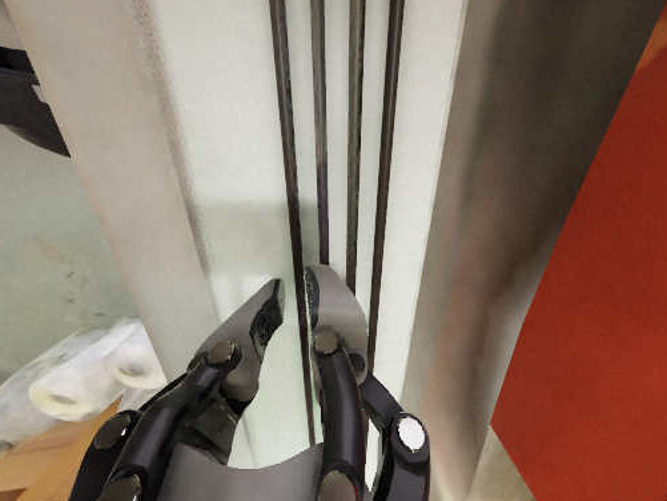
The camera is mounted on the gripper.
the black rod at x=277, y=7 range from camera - 0.078 m
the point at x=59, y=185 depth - 0.842 m
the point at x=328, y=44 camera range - 0.086 m
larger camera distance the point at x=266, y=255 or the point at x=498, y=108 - The point at x=266, y=255
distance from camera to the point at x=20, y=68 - 0.515 m
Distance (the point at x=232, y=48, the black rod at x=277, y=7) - 0.024 m
